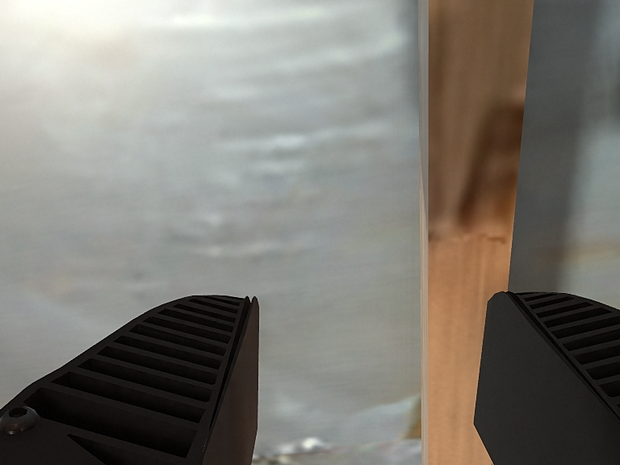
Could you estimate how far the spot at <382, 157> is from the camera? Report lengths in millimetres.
I'd say 187 mm.

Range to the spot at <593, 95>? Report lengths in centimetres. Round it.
17 cm from the camera.

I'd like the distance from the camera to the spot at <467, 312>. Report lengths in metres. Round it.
About 0.13 m.

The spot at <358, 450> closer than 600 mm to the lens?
Yes.

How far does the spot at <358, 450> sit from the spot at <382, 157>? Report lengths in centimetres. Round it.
My estimate is 13 cm.

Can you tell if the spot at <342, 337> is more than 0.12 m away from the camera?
Yes.

